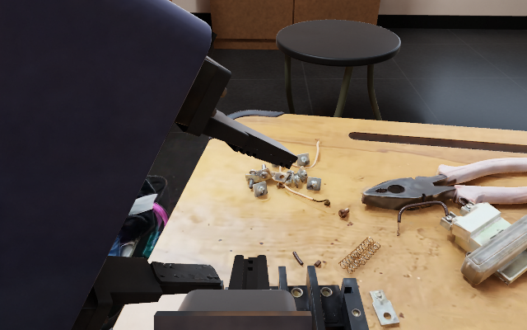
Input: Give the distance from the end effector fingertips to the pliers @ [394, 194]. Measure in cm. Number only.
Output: 21.5
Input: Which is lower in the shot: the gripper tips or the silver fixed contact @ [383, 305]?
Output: the silver fixed contact @ [383, 305]
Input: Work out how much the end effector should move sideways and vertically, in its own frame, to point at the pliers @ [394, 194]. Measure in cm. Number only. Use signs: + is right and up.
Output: (11.9, -6.0)
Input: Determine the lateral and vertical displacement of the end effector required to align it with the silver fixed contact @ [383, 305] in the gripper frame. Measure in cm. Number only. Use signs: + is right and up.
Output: (8.7, -9.1)
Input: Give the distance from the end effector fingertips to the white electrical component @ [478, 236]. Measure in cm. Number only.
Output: 21.1
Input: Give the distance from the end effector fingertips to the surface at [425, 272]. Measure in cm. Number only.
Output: 18.4
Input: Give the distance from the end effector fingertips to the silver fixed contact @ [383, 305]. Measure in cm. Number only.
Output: 14.5
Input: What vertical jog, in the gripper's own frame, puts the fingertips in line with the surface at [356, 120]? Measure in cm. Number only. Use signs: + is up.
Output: -4.7
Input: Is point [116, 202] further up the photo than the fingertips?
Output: yes
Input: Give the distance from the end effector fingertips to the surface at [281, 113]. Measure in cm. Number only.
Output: 34.7
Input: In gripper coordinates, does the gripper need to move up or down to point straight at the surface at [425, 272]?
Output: down
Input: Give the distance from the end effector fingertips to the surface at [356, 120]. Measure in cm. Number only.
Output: 35.1
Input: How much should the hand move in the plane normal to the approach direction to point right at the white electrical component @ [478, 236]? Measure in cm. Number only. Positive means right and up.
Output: (16.6, -6.5)
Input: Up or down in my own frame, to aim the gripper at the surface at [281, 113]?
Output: down
